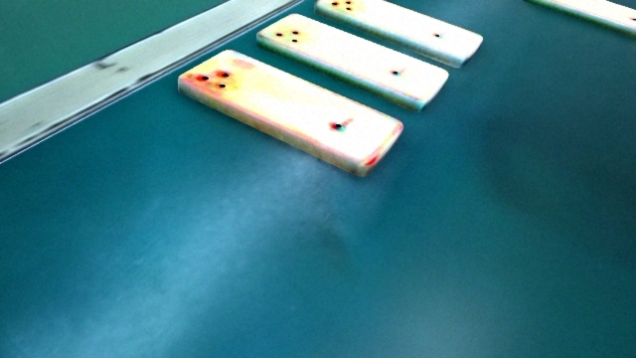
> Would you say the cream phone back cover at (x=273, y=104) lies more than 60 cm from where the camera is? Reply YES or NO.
NO.
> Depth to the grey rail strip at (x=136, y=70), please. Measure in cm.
30.3
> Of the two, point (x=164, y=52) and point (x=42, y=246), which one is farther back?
point (x=164, y=52)
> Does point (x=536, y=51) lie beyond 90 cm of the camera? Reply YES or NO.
NO.
